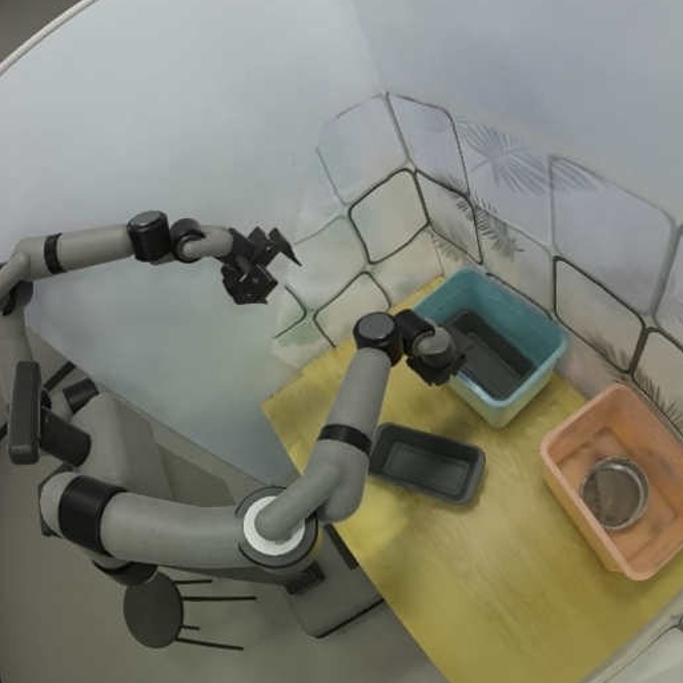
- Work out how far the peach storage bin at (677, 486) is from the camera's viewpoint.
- 55.7 cm
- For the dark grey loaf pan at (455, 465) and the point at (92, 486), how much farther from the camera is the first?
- 45.3 cm
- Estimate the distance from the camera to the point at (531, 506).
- 73.4 cm
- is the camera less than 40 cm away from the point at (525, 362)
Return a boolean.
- False
